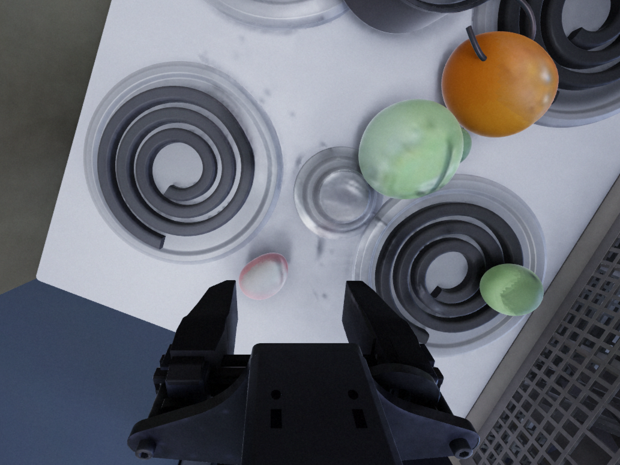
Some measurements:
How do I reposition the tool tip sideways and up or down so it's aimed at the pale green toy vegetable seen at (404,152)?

right by 5.4 cm, then up by 6.9 cm

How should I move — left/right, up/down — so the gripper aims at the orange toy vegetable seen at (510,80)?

right by 10.4 cm, then up by 10.1 cm

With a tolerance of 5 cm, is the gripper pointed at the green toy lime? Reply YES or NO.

NO

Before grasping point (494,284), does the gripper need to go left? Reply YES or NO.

NO

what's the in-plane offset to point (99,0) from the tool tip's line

left by 10.8 cm, then up by 14.4 cm

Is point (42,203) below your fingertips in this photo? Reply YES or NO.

NO

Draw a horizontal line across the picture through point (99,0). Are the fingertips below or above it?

below

